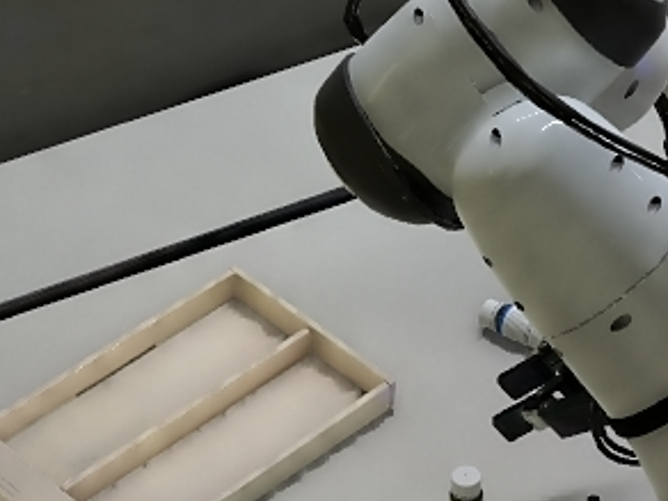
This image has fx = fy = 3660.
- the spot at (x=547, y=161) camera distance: 2.0 m
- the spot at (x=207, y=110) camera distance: 3.0 m
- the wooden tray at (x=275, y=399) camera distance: 2.8 m
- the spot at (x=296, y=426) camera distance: 2.7 m
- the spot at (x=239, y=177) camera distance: 2.9 m
